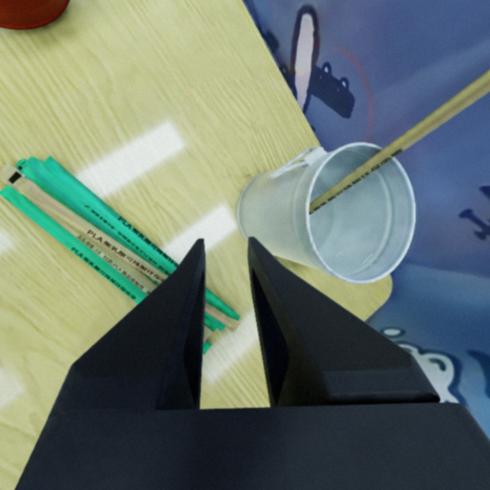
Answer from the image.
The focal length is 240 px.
| fingers to the green straw @ (x=27, y=172) forward along the gripper's axis (meters) | 0.095 |
| required lateral move for the green straw @ (x=27, y=172) | left |
| point (x=19, y=29) along-axis offset from the fingertips (meters) | 0.163 |
| the tan straw @ (x=148, y=270) left or right of hand | left |
